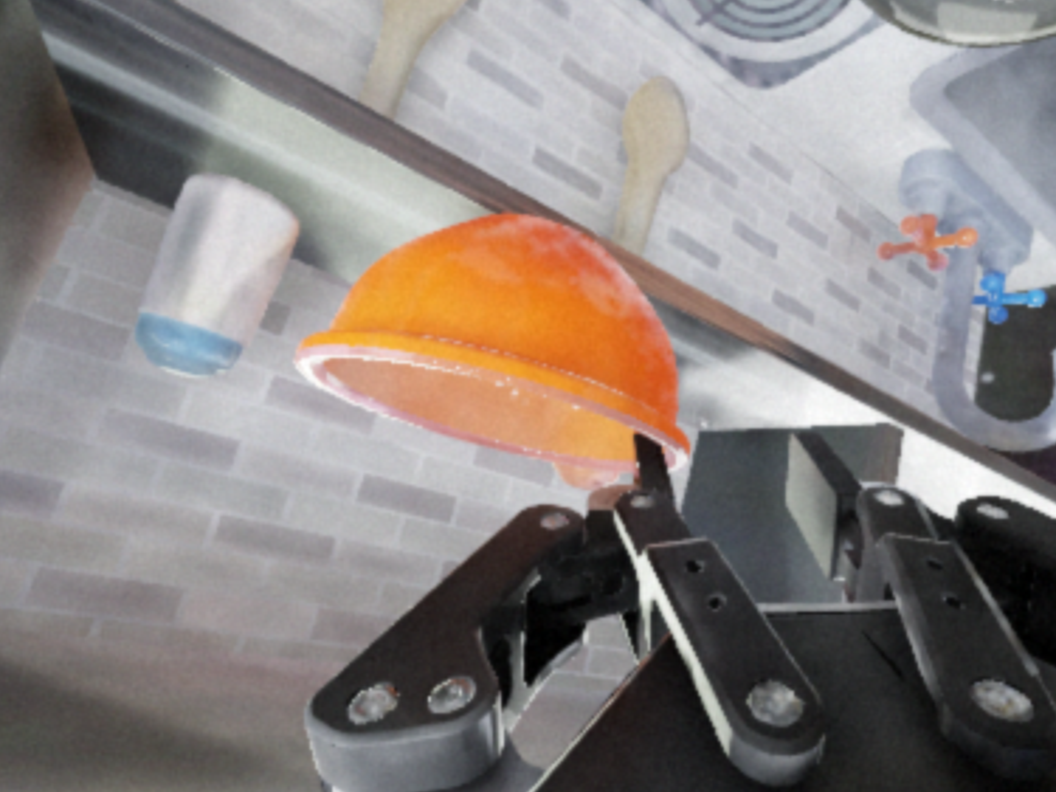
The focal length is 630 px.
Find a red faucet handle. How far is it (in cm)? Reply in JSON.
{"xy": [927, 224], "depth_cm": 40.2}
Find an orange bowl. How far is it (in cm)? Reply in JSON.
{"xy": [564, 339], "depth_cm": 13.8}
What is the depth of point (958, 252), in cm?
42.3
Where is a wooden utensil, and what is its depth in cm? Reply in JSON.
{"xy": [660, 145], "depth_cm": 35.2}
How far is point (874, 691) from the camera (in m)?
0.077
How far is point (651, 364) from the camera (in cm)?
15.4
